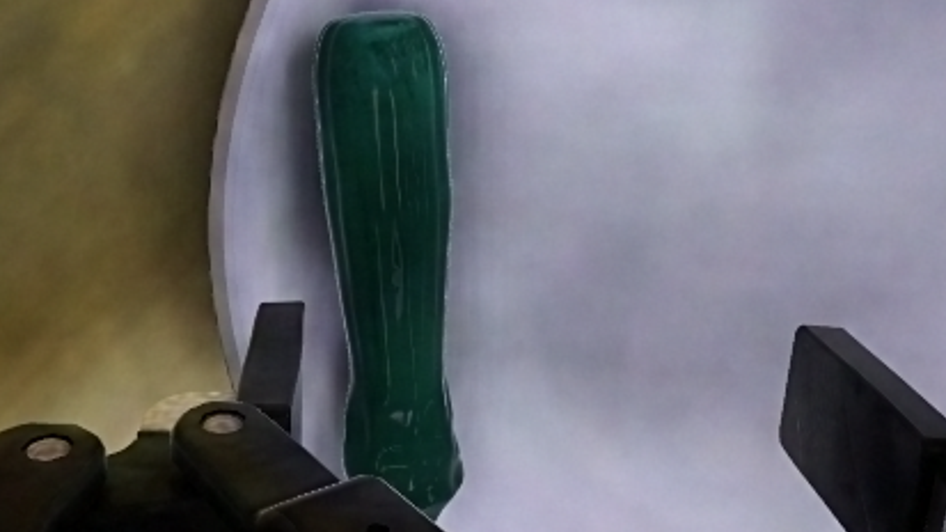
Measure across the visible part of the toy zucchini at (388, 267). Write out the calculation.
Real size ≈ 2.2 cm
Endpoints: (334, 269), (448, 265)
Size in pixels = √((448 - 334)² + (269 - 265)²) = 114 px
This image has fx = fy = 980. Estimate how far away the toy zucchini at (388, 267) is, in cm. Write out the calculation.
Depth = focal length · real size / size in pixels = 980 · 2.2 / 114 = 18.9 cm
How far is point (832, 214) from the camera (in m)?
0.204
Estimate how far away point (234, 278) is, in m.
0.188
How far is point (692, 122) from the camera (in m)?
0.200
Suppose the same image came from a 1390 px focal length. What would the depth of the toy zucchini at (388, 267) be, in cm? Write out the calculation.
Depth = focal length · real size / size in pixels = 1390 · 2.2 / 114 = 26.8 cm
